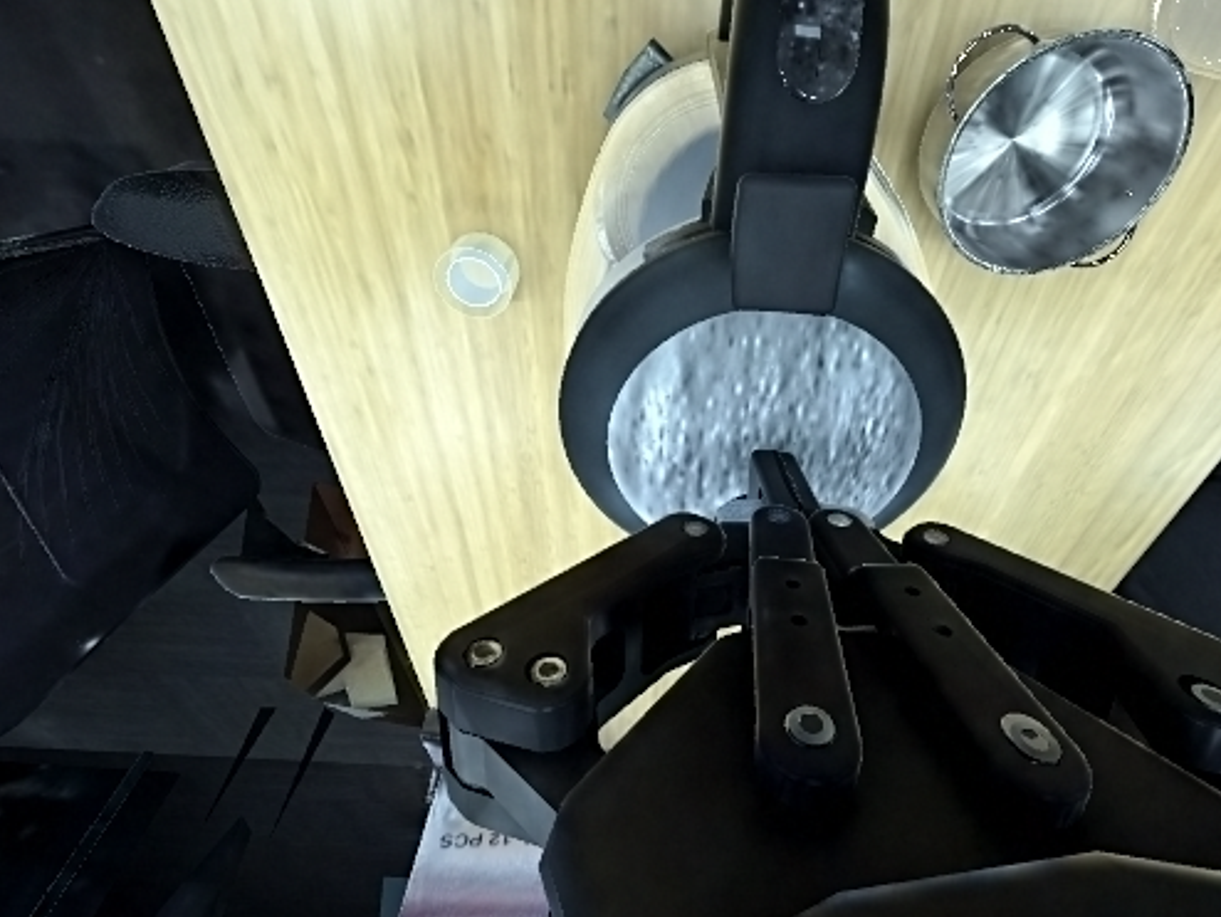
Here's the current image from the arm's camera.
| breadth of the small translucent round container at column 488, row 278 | 6 centimetres |
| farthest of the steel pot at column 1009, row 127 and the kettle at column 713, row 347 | the steel pot |
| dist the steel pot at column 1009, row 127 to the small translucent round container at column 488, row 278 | 34 centimetres |
